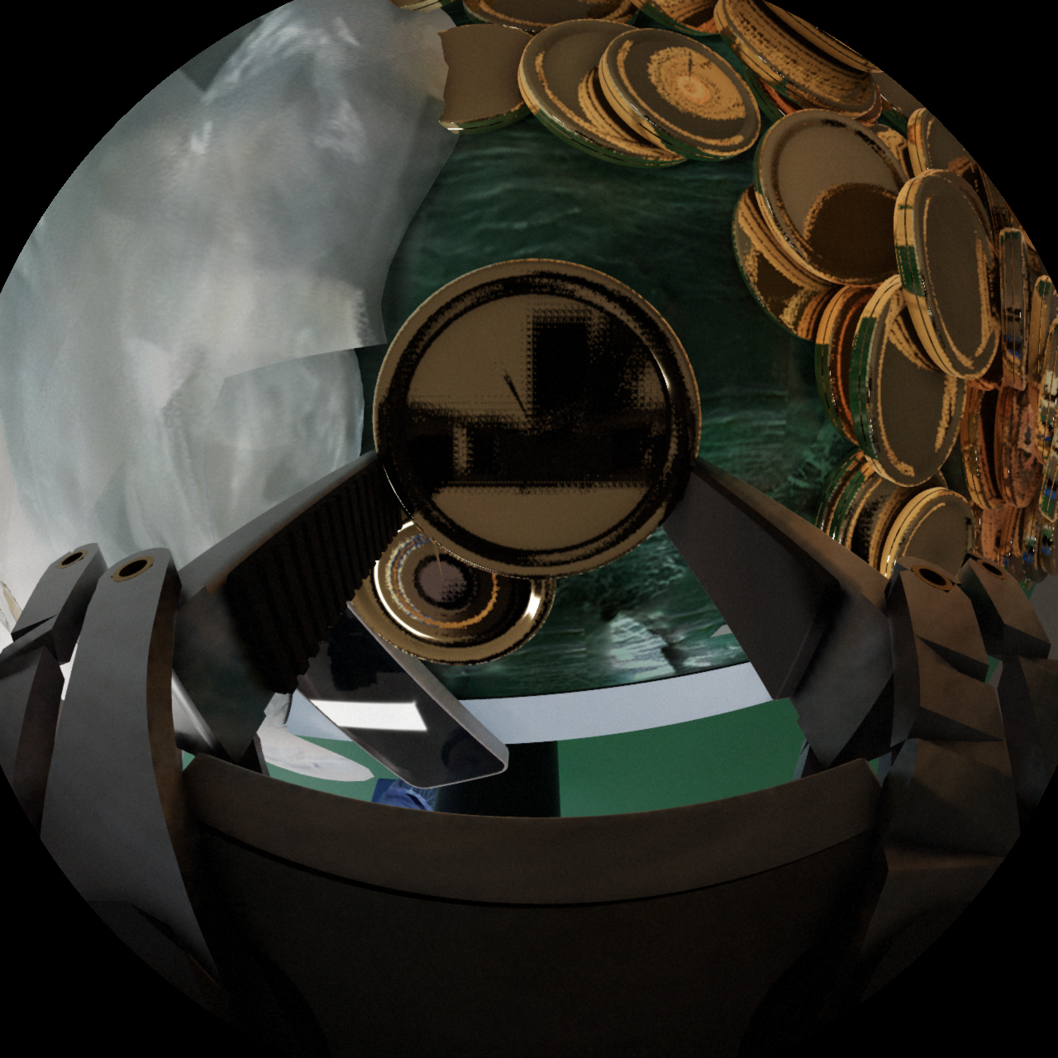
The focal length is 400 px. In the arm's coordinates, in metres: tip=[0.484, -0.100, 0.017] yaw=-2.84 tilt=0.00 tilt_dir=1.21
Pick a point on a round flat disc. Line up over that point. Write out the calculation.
Round flat disc: pixel (691, 115)
Spot straight below the gripper: (533, 448)
Error right in the picture ≈ 0.050 m
Error up in the picture ≈ 0.126 m
Picture right, in the arm's axes = (cos(yaw), sin(yaw)) = (cos(-2.84), sin(-2.84)) = (-0.955, -0.297)
Picture up, in the arm's axes = (-sin(yaw), cos(yaw)) = (0.297, -0.955)
Move = error right * picture right + error up * picture up = 0.050 * (-0.955, -0.297) + 0.126 * (0.297, -0.955) = (-0.010, -0.135) m
Target = tip + move = (0.484, -0.100) + (-0.010, -0.135) = (0.474, -0.235) m
Length of the move = sqrt((-0.010)^2 + (-0.135)^2) = 0.135 m
Lined up already (within 0.02 m)? 0.135 >= 0.02, so no
